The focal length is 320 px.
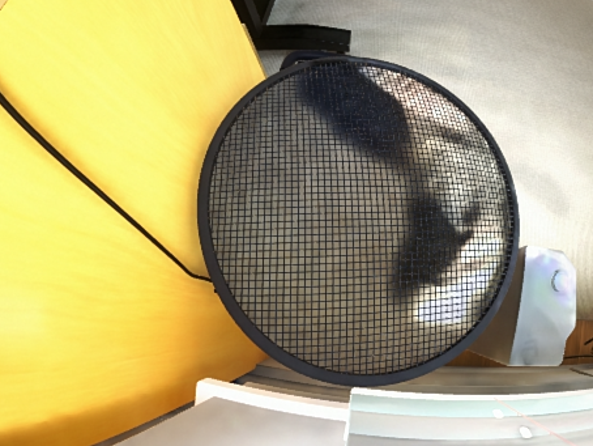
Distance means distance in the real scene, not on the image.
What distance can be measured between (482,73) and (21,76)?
42.10 inches

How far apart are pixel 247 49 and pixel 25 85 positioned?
331 millimetres

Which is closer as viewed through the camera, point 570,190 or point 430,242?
point 430,242

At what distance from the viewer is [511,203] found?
32.2 cm

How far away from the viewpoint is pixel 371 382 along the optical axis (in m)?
0.26

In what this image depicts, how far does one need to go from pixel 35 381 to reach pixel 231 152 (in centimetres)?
27.7

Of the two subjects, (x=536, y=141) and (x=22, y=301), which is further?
(x=536, y=141)

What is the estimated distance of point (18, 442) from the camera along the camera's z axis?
0.361 ft

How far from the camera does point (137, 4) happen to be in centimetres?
18.9

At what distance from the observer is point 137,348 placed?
0.24 meters

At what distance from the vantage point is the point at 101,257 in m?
0.20

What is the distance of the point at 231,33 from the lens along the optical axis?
1.140 ft

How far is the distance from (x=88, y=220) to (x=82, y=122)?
6.4 cm

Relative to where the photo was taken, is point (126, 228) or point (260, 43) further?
point (260, 43)

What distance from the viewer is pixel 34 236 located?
14.2 cm

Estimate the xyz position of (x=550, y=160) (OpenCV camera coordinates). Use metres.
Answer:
(0.716, -0.187, 0.709)

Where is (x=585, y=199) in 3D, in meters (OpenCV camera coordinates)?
(0.819, -0.080, 0.660)

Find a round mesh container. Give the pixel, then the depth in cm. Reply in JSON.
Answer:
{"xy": [370, 243], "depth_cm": 38.9}
